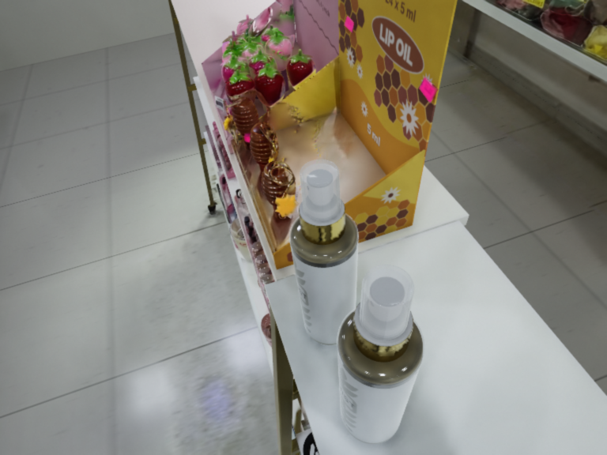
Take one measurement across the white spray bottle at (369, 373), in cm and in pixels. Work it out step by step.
Real span ≈ 3.8 cm
Opposite edges: (338, 368), (414, 382)
Apparent span = √((414 − 338)² + (382 − 368)²) = 77 px
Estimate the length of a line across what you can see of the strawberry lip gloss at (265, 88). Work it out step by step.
Real span ≈ 3.6 cm
Opposite edges: (256, 95), (282, 76)
Apparent span = √((282 − 256)² + (95 − 76)²) = 32 px
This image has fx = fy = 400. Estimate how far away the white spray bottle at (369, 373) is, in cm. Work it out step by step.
Depth = focal length × real span ÷ apparent span = 400 × 3.8 ÷ 77 = 19.7 cm
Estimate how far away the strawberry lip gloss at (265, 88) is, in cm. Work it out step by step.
Depth = focal length × real span ÷ apparent span = 400 × 3.6 ÷ 32 = 45.0 cm
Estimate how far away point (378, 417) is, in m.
0.219
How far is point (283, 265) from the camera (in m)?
0.367
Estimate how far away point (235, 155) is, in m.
0.452
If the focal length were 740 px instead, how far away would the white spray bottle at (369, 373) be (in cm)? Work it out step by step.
Depth = focal length × real span ÷ apparent span = 740 × 3.8 ÷ 77 = 36.5 cm
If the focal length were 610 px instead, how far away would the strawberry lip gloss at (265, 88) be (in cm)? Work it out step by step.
Depth = focal length × real span ÷ apparent span = 610 × 3.6 ÷ 32 = 68.6 cm
